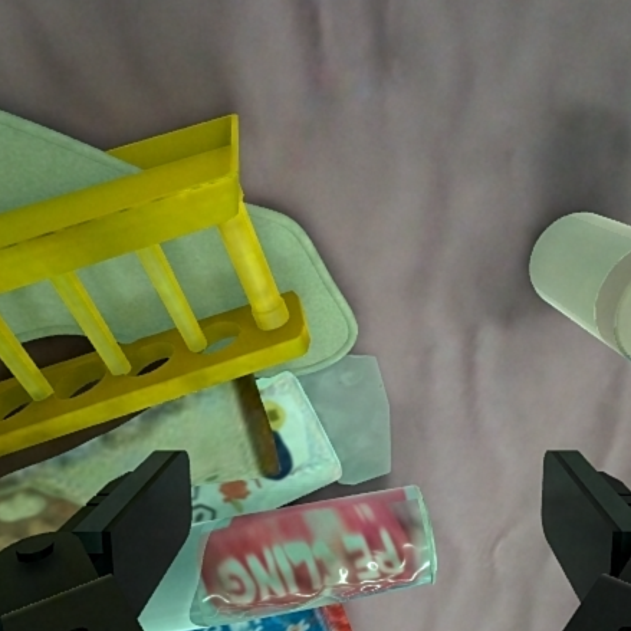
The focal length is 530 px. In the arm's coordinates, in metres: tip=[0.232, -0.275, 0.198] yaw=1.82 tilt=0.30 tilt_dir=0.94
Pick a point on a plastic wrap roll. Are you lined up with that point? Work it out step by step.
Plastic wrap roll: at (375, 555)
Where the gripper would land: (321, 302)
Error right in the image ≈ 0.015 m
Error up in the image ≈ -0.102 m
Image right, in the arm's axes = (cos(yaw), sin(yaw)) = (cos(1.82), sin(1.82)) = (-0.247, 0.969)
Image up, in the arm's axes = (-sin(yaw), cos(yaw)) = (-0.969, -0.247)
Move = error right · image right + error up · image up = 0.015 · (-0.247, 0.969) + (-0.102) · (-0.969, -0.247) = (0.095, 0.040) m
New position = tip + move = (0.232, -0.275) + (0.095, 0.040) = (0.327, -0.235) m
Distance to move = √(0.095² + 0.040²) = 0.103 m
Lined up (within 0.02 m)? 0.103 ≥ 0.02, so no
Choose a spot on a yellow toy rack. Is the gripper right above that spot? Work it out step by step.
Yellow toy rack: at (16, 250)
Where the gripper would land: (321, 302)
Error right in the image ≈ -0.085 m
Error up in the image ≈ 0.052 m
Image right, in the arm's axes = (cos(yaw), sin(yaw)) = (cos(1.82), sin(1.82)) = (-0.247, 0.969)
Image up, in the arm's axes = (-sin(yaw), cos(yaw)) = (-0.969, -0.247)
Move = error right · image right + error up · image up = -0.085 · (-0.247, 0.969) + 0.052 · (-0.969, -0.247) = (-0.029, -0.095) m
New position = tip + move = (0.232, -0.275) + (-0.029, -0.095) = (0.203, -0.370) m
Distance to move = √((-0.029)² + (-0.095)²) = 0.099 m
Lined up (within 0.02 m)? 0.099 ≥ 0.02, so no
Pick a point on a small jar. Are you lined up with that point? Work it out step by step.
Small jar: at (575, 255)
Where the gripper would land: (321, 302)
Error right in the image ≈ 0.110 m
Error up in the image ≈ 0.026 m
Image right, in the arm's axes = (cos(yaw), sin(yaw)) = (cos(1.82), sin(1.82)) = (-0.247, 0.969)
Image up, in the arm's axes = (-sin(yaw), cos(yaw)) = (-0.969, -0.247)
Move = error right · image right + error up · image up = 0.110 · (-0.247, 0.969) + 0.026 · (-0.969, -0.247) = (-0.052, 0.100) m
New position = tip + move = (0.232, -0.275) + (-0.052, 0.100) = (0.180, -0.175) m
Distance to move = √((-0.052)² + 0.100²) = 0.113 m
Lined up (within 0.02 m)? 0.113 ≥ 0.02, so no
